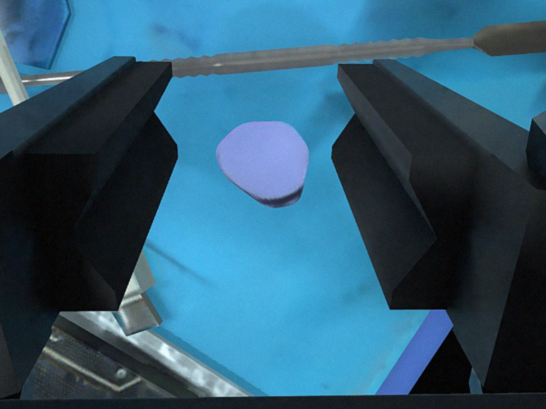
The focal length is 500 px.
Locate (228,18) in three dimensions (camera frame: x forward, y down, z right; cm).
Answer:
(12.1, -4.5, -1.1)

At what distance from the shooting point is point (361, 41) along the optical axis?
12.2 centimetres

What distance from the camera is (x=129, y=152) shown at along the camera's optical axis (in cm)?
8.6

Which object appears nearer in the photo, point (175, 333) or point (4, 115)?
point (4, 115)

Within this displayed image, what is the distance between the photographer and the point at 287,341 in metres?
0.125

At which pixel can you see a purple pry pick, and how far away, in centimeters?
(284, 161), 11.9 centimeters

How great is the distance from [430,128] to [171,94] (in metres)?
0.074

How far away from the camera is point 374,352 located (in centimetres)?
12.6

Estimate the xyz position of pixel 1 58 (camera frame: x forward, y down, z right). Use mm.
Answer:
(109, -32, -59)

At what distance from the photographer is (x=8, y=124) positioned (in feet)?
0.198

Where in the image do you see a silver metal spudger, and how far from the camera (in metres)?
(520, 43), 0.121 metres

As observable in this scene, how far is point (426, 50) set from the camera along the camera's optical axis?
0.391 feet

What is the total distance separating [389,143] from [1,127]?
0.047 m

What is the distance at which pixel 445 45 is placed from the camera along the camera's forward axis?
11.9 centimetres

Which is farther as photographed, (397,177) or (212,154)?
(212,154)

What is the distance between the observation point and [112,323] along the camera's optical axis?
0.119 meters

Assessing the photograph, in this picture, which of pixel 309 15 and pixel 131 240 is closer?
pixel 131 240

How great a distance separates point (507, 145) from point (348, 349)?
82 mm
